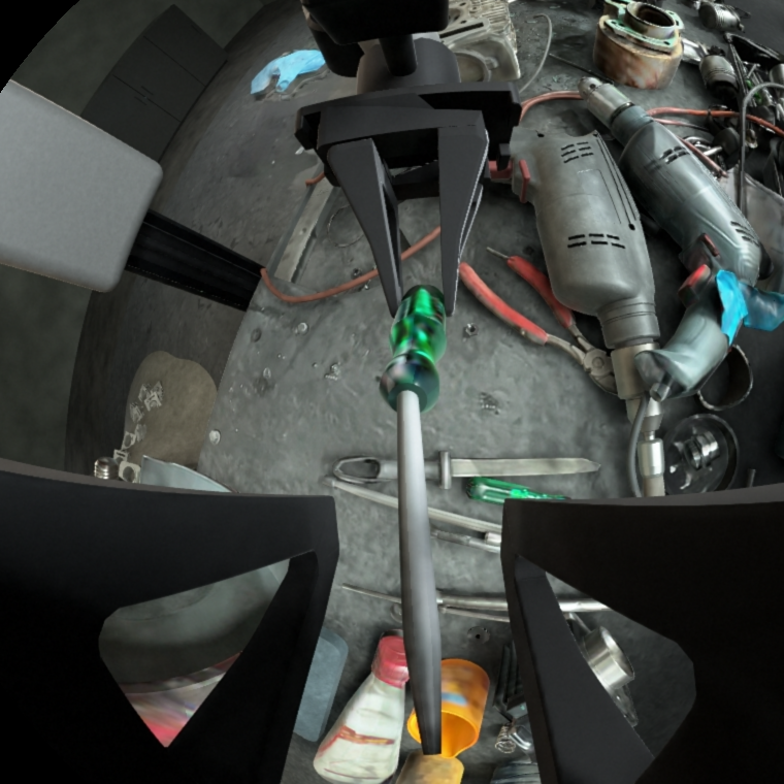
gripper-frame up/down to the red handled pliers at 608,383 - up: 0.6 in
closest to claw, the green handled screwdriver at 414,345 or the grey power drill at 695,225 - the green handled screwdriver
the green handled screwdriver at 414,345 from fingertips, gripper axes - left: 0.1 in, up: 1.5 in, forward: 1.7 in
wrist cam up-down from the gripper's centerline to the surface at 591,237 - up: 4.6 in
